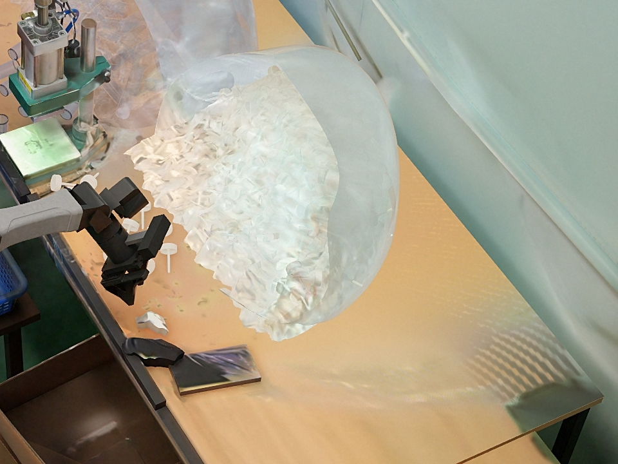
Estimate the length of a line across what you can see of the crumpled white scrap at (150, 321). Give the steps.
Real size ≈ 6.4 cm
Edge pixels: (135, 317), (166, 326)
Size in pixels = √((166 − 135)² + (326 − 317)²) = 32 px
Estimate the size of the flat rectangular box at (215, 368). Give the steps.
Real size ≈ 16.0 cm
Edge pixels: (172, 376), (254, 362)
Size in pixels = √((254 − 172)² + (376 − 362)²) = 83 px
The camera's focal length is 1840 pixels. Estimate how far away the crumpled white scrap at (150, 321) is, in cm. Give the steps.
Distance from the camera = focal length × real size / size in pixels = 1840 × 6.4 / 32 = 368.0 cm
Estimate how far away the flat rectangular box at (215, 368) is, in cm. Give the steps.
Distance from the camera = focal length × real size / size in pixels = 1840 × 16.0 / 83 = 354.7 cm
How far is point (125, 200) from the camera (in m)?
3.346
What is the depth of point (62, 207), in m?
3.248
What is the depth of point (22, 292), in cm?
370.8
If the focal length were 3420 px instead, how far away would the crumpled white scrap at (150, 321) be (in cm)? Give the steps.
Distance from the camera = focal length × real size / size in pixels = 3420 × 6.4 / 32 = 684.0 cm
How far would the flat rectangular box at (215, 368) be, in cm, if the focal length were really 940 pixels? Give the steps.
Distance from the camera = focal length × real size / size in pixels = 940 × 16.0 / 83 = 181.2 cm
